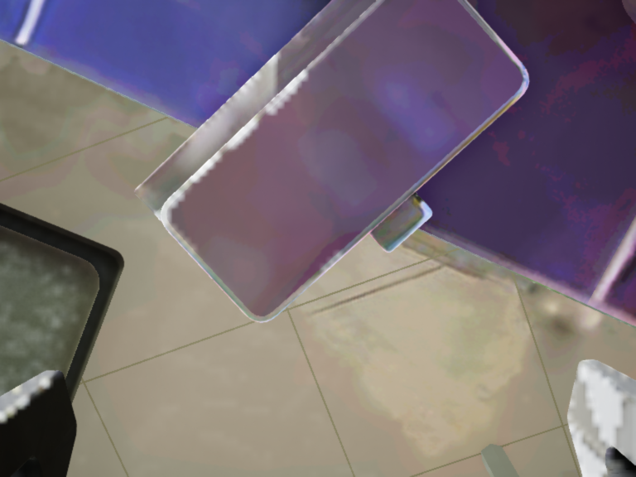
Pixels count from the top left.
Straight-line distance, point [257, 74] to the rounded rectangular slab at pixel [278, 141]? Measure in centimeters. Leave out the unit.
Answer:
3.4
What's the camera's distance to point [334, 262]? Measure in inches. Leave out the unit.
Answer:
11.4
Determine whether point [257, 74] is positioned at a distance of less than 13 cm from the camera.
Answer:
no
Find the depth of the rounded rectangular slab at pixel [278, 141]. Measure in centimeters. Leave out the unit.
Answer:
28.5
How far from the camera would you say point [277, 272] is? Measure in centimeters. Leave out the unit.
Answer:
29.1
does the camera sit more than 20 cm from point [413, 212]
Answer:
yes
